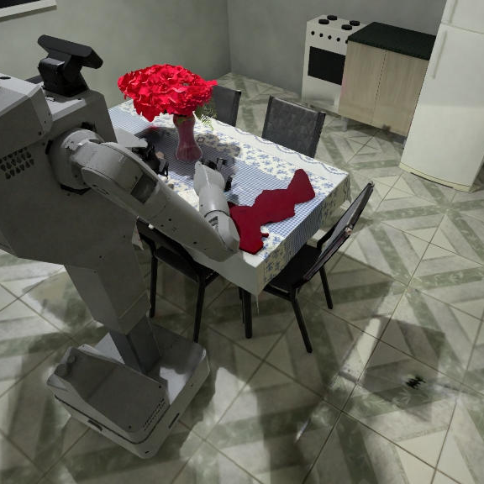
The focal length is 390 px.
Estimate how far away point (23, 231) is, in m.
0.938
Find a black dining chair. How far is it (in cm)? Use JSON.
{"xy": [290, 274], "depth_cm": 196.9}
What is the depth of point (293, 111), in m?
2.237
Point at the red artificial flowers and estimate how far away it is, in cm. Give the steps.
Position in the image: (154, 91)
Opposite edges: (165, 114), (171, 65)
Apparent span = √((171 − 165)² + (114 − 65)²) = 49 px
Physical span ≈ 21.7 cm
Depth = focal length × physical span / apparent span = 390 × 21.7 / 49 = 172.7 cm
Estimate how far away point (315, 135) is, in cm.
222.0
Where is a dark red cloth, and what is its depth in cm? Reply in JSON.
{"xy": [279, 210], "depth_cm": 175.1}
